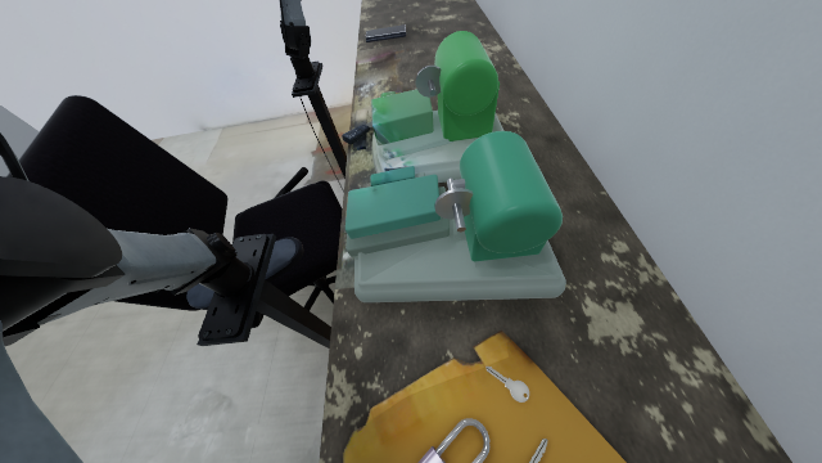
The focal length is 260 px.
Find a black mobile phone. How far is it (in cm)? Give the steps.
Location: (396, 32)
Edges: (366, 36), (405, 30)
Apparent size = sqrt((405 - 366)**2 + (36 - 30)**2) = 39 px
True size ~ 16.4 cm
Depth = focal length * true size / apparent size = 260 * 16.4 / 39 = 109.3 cm
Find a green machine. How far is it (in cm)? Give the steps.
Location: (514, 260)
Edges: (345, 219), (562, 213)
Apparent size = sqrt((562 - 345)**2 + (219 - 213)**2) = 217 px
True size ~ 31.7 cm
Depth = focal length * true size / apparent size = 260 * 31.7 / 217 = 38.0 cm
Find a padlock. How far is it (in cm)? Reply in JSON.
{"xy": [437, 458], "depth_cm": 30.1}
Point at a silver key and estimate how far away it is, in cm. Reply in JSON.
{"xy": [520, 387], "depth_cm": 34.6}
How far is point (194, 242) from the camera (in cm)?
33.9
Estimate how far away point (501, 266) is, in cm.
41.3
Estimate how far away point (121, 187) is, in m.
0.716
